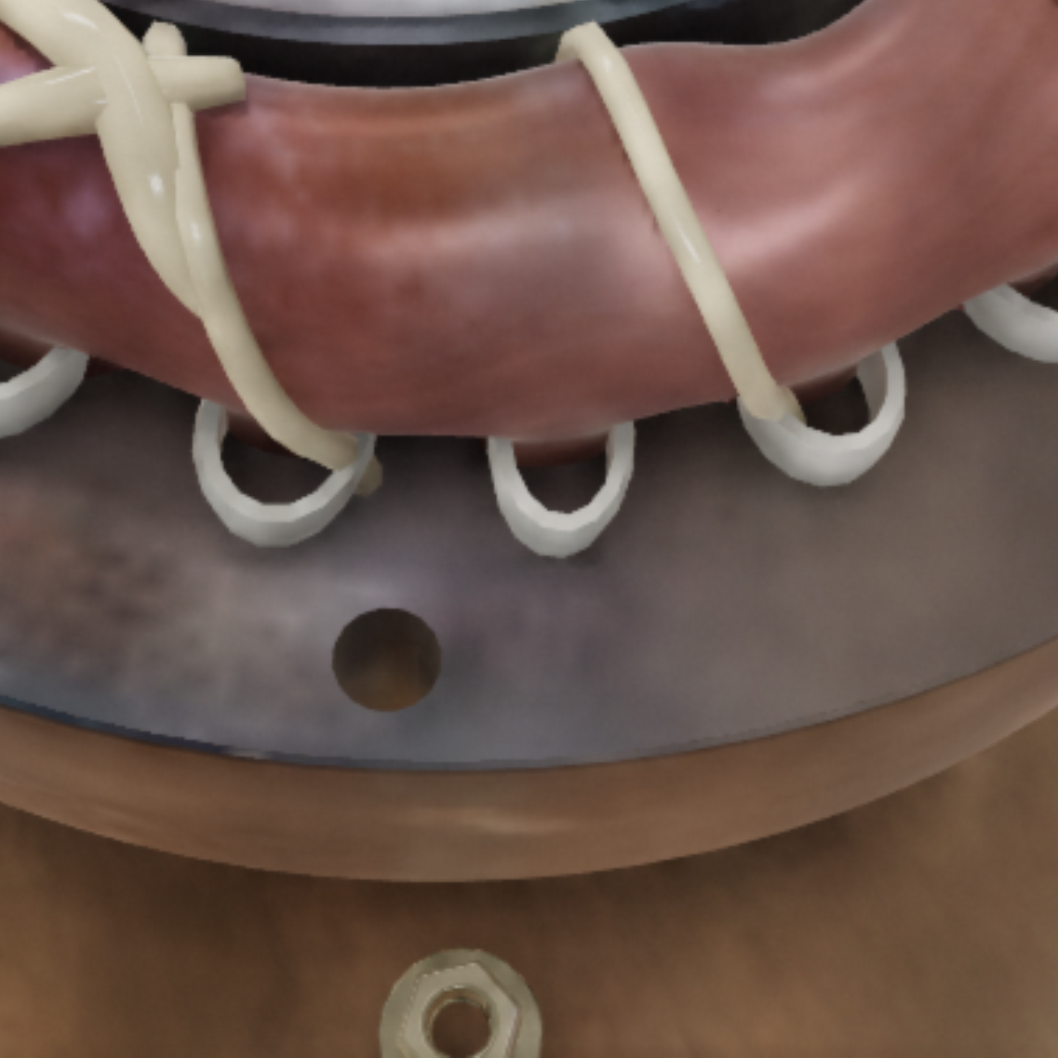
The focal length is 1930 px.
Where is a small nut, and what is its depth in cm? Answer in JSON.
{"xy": [411, 1031], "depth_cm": 12.8}
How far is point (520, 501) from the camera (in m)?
0.091
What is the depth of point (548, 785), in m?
0.091
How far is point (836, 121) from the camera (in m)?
0.081
